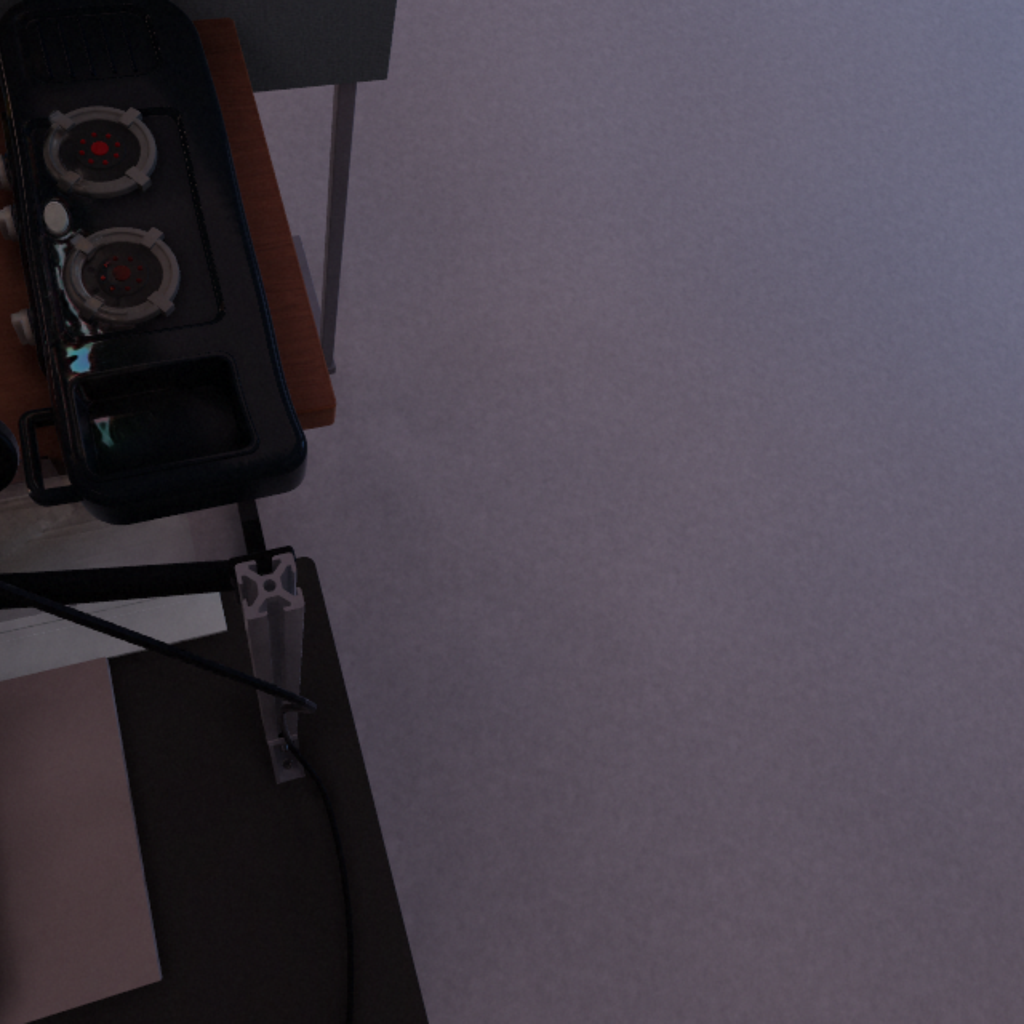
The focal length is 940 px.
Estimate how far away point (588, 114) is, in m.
1.82
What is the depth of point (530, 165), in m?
1.75
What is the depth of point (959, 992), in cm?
134.3
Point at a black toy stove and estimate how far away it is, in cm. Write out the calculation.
Position in the image: (149, 402)
Edges: (24, 270), (250, 235)
Size in the image = √((250 − 24)² + (270 − 235)²) = 229 px
Real size ≈ 16.3 cm
Distance = focal length × real size / size in the image = 940 × 16.3 / 229 = 66.9 cm
